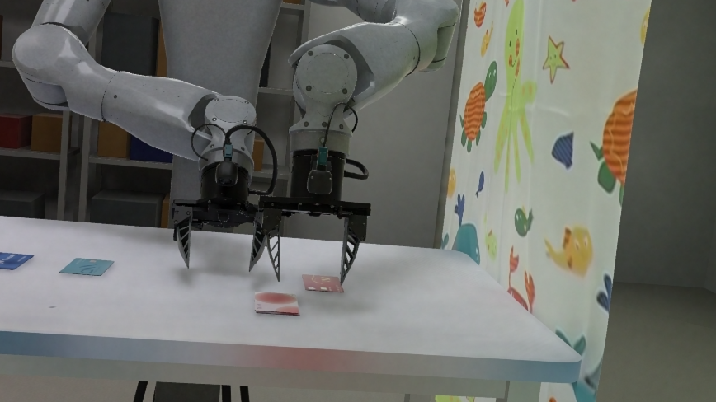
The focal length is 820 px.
How far from point 214,40 is the blue card at 19,259 in m? Digits only. Answer: 0.520
How much distance separates the camera from the pink card at 291,306 in m? Digits only. Answer: 1.023
Between the red card at 334,283 and the teal card at 103,266, what's the distance in m? Digits only. Answer: 0.322
